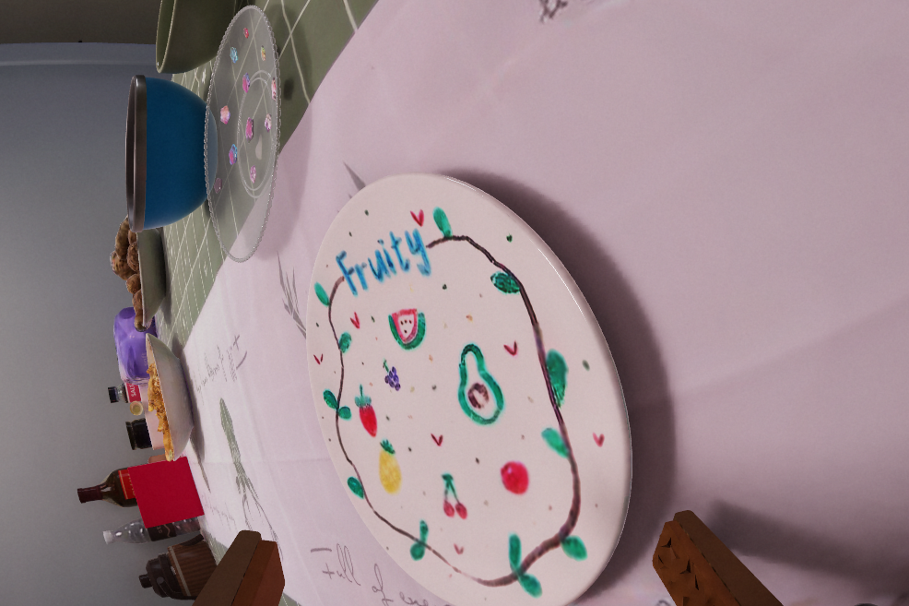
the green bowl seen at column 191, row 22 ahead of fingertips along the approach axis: 8.0 in
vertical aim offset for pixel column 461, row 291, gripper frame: 1.6 in up
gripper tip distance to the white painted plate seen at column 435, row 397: 2.7 in
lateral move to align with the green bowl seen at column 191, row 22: 6.1 in left
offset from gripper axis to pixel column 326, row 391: 1.9 in left and 0.5 in down
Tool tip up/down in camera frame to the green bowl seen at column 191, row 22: up
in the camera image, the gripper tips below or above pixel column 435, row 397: below
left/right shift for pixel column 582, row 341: 0.9 in right
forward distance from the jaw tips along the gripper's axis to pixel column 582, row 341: 0.8 in
